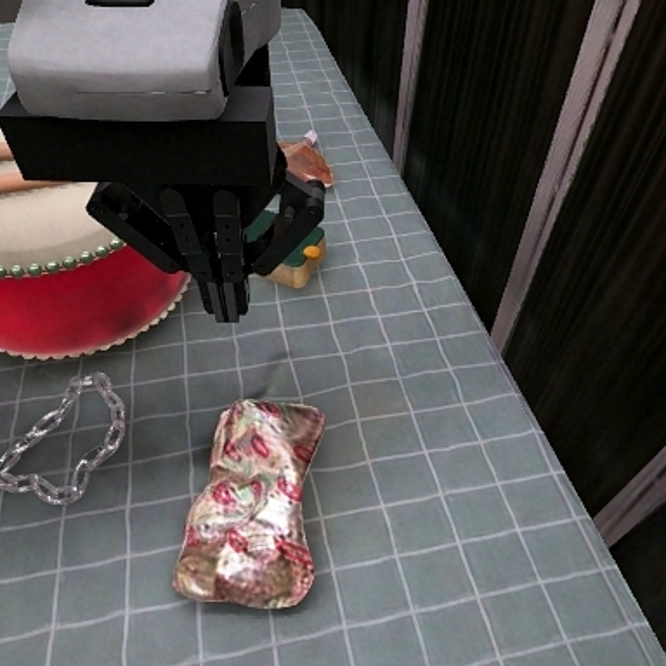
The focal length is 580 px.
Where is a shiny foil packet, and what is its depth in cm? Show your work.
Pixel: (247, 548)
Edge pixels: (240, 603), (263, 401)
Span in the image = √((263 − 240)² + (603 − 401)²) = 203 px
True span ≈ 14.7 cm
Distance = focal length × true span / span in the image = 580 × 14.7 / 203 = 42.0 cm
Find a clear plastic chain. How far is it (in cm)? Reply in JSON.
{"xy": [6, 458], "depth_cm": 45.9}
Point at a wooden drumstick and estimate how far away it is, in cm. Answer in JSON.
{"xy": [7, 182], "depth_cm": 47.0}
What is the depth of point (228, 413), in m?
0.478
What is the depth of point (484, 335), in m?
0.570
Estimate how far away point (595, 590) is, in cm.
41.6
